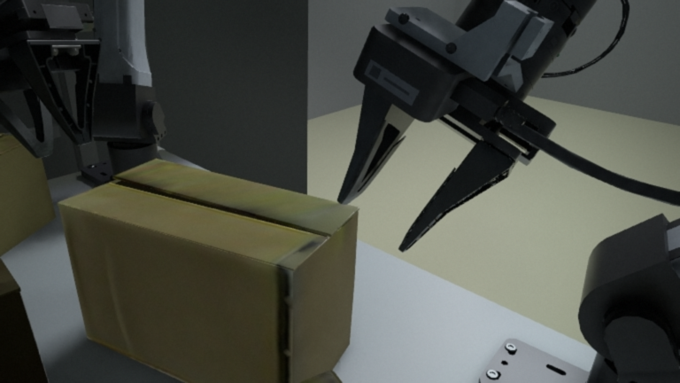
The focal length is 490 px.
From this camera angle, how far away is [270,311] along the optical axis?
0.315 meters

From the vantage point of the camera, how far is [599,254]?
332 mm

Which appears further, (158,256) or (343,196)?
(158,256)

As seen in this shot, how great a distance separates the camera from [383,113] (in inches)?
10.68

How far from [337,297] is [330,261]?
4.3cm

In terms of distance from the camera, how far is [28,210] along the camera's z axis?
1.851ft

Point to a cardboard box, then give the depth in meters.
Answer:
(227, 280), 0.323 meters

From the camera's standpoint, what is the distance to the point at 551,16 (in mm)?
252

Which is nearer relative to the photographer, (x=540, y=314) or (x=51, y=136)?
(x=51, y=136)

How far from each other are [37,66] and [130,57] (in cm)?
26.1

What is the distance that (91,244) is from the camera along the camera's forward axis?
1.228 feet

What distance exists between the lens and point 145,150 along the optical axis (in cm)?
65.3

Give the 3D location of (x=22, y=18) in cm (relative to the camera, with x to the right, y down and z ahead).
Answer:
(-21.6, -11.8, 33.7)

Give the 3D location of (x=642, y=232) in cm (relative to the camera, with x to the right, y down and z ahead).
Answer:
(19.4, 2.6, 31.8)

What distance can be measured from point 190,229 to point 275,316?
0.086m

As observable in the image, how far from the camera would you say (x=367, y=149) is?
0.282m

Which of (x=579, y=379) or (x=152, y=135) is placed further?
(x=152, y=135)

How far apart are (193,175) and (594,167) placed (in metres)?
0.323
